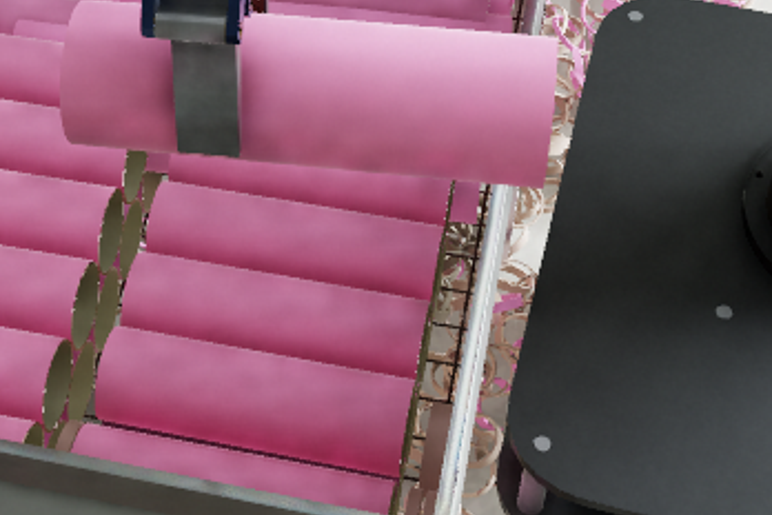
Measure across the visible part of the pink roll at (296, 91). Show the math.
Real size ≈ 16.9 cm
Opposite edges: (60, 72), (552, 113)
Size in pixels = √((552 − 60)² + (113 − 72)²) = 494 px
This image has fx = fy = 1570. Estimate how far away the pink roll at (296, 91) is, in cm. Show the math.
Depth = focal length × real size ÷ size in pixels = 1570 × 16.9 ÷ 494 = 53.7 cm
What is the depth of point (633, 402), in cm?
117.6
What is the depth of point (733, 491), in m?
1.128
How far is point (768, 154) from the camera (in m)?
1.305
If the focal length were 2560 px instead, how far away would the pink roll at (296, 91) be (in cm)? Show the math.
Depth = focal length × real size ÷ size in pixels = 2560 × 16.9 ÷ 494 = 87.6 cm
